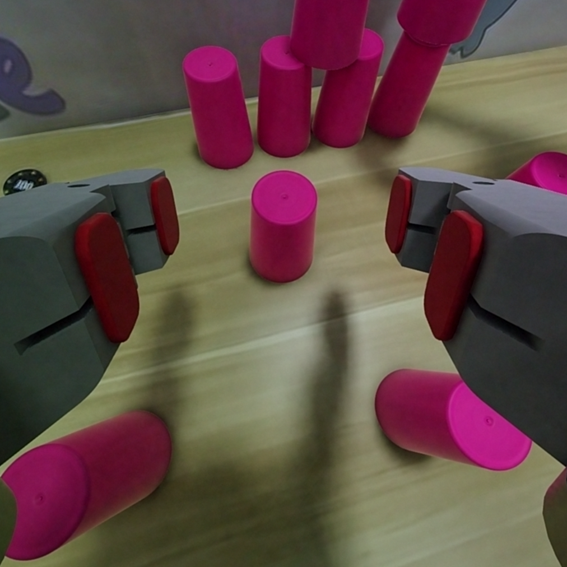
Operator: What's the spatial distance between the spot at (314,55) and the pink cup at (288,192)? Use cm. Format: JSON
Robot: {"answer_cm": 12.3}
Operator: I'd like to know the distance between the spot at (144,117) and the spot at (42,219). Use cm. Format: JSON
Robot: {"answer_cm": 33.3}
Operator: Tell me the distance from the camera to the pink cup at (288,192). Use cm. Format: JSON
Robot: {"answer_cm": 18.5}
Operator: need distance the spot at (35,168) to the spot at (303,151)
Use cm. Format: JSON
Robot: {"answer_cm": 27.8}
